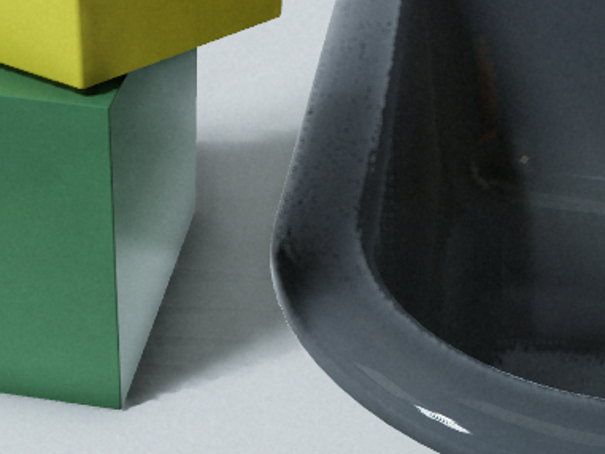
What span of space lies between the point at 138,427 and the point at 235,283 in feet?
0.088

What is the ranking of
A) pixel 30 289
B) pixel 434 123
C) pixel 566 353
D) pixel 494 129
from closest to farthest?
pixel 30 289, pixel 566 353, pixel 434 123, pixel 494 129

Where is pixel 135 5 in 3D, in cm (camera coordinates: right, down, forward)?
(-1.5, -1.9, 10.2)

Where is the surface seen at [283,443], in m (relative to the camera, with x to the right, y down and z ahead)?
(-0.002, 0.022, 0.120)

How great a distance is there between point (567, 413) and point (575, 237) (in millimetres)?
146

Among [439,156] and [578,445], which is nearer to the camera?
[578,445]

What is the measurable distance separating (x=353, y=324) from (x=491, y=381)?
1.7 centimetres

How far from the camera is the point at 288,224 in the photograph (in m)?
0.145

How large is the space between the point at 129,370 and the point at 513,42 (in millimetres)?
165

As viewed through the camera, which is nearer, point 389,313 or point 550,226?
point 389,313

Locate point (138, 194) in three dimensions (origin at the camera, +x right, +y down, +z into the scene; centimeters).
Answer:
(-1.7, -0.3, 11.8)

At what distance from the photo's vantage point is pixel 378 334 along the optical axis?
0.128m

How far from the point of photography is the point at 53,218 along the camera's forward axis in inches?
4.29

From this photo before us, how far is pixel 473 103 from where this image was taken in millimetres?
265

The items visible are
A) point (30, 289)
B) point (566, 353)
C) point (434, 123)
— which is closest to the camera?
point (30, 289)

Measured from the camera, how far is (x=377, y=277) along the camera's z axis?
13.9 centimetres

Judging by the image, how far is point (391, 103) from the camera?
177mm

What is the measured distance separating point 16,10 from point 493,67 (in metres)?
0.179

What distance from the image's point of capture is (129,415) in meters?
0.122

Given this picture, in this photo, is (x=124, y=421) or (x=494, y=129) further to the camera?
(x=494, y=129)

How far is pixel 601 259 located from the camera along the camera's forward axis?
0.254 metres

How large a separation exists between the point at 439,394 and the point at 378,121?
2.30 inches

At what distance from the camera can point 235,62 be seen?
18.9 cm
